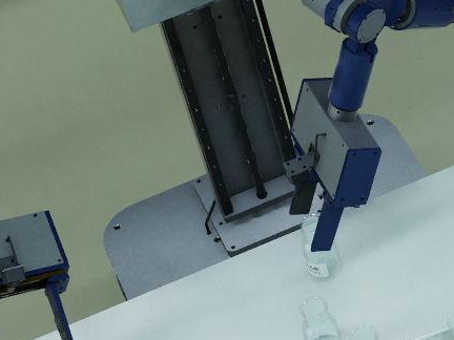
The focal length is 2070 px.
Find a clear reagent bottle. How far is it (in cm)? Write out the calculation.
Pixel: (317, 317)
Edges: (303, 336), (338, 326)
Apparent size = √((338 − 303)² + (336 − 326)²) = 36 px
True size ≈ 4.4 cm
Depth = focal length × true size ÷ apparent size = 2070 × 4.4 ÷ 36 = 253.0 cm
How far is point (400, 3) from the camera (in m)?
2.509
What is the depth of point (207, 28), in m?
3.055
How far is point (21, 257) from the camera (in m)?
2.536
